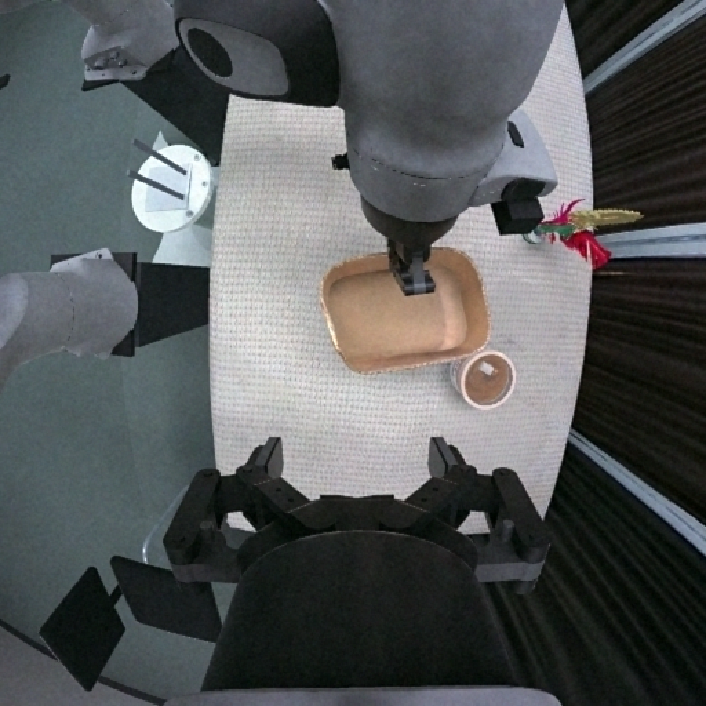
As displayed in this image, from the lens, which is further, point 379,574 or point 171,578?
point 171,578

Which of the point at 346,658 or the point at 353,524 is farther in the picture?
the point at 353,524

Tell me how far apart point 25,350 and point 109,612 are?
1134mm

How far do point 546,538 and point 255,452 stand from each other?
0.15m

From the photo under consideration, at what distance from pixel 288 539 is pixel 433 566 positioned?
59mm

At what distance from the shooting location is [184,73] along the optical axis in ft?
1.52

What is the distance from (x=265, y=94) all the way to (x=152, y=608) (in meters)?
1.43

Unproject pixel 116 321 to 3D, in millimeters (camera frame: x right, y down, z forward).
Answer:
(-359, -47, 466)

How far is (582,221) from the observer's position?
382 mm

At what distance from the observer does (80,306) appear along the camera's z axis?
0.38 metres

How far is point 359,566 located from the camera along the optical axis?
0.223ft

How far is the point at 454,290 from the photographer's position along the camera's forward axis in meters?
0.40

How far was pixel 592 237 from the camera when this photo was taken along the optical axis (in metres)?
0.35

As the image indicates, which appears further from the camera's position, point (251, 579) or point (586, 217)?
point (586, 217)

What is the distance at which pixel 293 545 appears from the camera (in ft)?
0.26

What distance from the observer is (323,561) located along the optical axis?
0.230 feet

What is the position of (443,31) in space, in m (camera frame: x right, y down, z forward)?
(0.027, -0.096, 0.075)
